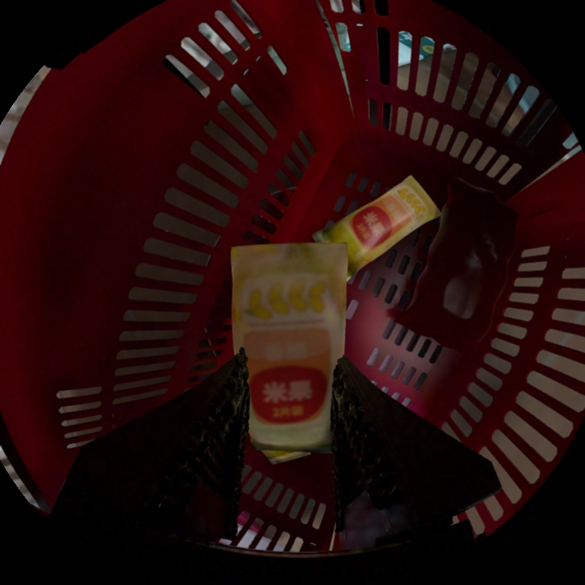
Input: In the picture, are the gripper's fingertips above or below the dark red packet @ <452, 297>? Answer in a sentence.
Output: The gripper's fingertips appear below the dark red packet @ <452, 297> in the picture.
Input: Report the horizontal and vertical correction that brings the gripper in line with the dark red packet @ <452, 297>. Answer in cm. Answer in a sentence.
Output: Pointing the fingers straight at the dark red packet @ <452, 297> calls for a shift of 10 centimeters to the right and 1 centimeter up.
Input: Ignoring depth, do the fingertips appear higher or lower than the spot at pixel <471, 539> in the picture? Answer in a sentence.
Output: The fingertips are higher in the picture.
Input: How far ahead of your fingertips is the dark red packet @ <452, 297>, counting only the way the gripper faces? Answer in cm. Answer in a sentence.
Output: In the pointing direction, the distance still to close between the jaws and the dark red packet @ <452, 297> is 3 centimeters.
